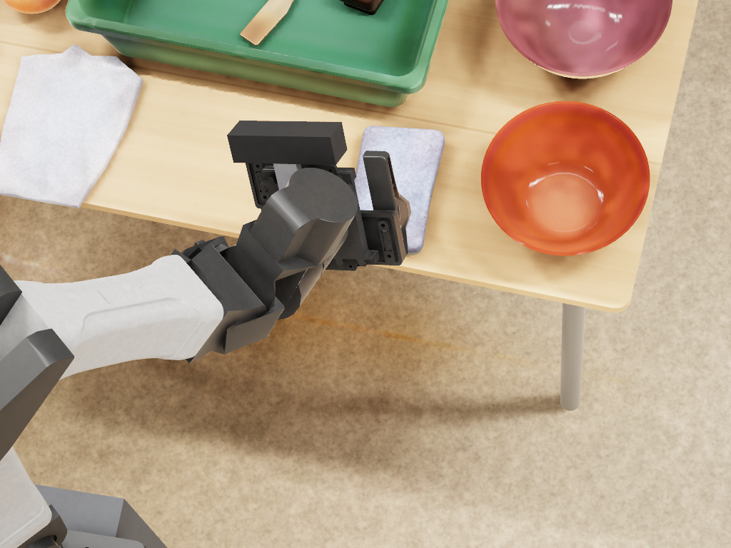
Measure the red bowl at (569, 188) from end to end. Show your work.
True span ≈ 14.5 cm
Opposite edges: (481, 178), (650, 178)
Apparent span = 650 − 481 = 169 px
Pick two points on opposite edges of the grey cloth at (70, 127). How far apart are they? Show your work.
True span ≈ 11.3 cm
Opposite edges: (7, 111), (120, 140)
Apparent span = √((120 − 7)² + (140 − 111)²) = 117 px
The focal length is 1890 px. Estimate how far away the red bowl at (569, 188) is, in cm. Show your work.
Depth = focal length × true span ÷ apparent span = 1890 × 14.5 ÷ 169 = 162.2 cm
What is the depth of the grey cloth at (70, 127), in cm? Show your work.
Depth = focal length × true span ÷ apparent span = 1890 × 11.3 ÷ 117 = 182.5 cm
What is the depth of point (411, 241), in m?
1.663
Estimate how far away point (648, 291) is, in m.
2.123
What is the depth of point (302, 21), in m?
1.766
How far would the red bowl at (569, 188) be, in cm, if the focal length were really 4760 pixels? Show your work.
Depth = focal length × true span ÷ apparent span = 4760 × 14.5 ÷ 169 = 408.4 cm
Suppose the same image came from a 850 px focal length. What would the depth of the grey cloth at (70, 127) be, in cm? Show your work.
Depth = focal length × true span ÷ apparent span = 850 × 11.3 ÷ 117 = 82.1 cm
